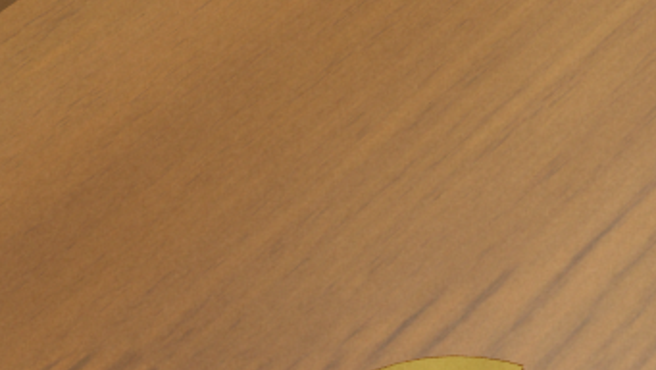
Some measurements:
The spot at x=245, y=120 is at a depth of 25.4 cm.
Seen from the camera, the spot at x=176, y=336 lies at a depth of 23.0 cm.
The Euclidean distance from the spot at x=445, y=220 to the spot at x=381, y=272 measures 1.5 cm.
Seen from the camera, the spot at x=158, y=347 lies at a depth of 23.0 cm.
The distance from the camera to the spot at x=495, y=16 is 25.4 cm.
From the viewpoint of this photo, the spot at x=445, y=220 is 22.9 cm away.
